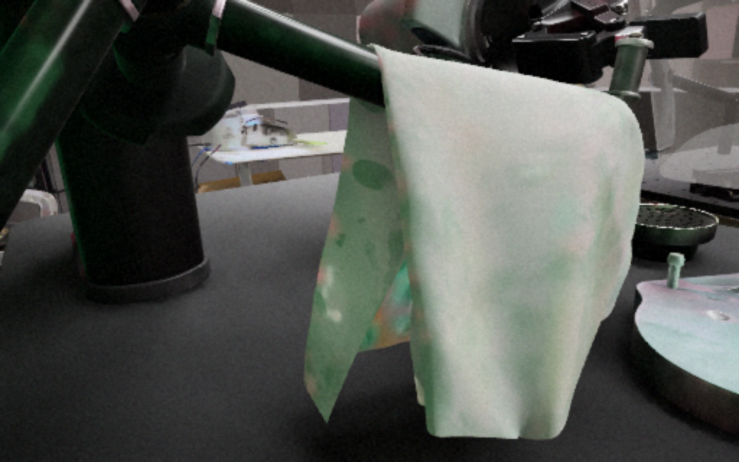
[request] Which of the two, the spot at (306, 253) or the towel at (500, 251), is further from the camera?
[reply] spot at (306, 253)
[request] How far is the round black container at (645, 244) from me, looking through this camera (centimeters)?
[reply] 48
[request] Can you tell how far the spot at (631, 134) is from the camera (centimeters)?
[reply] 22
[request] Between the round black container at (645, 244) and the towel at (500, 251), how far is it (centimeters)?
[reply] 34
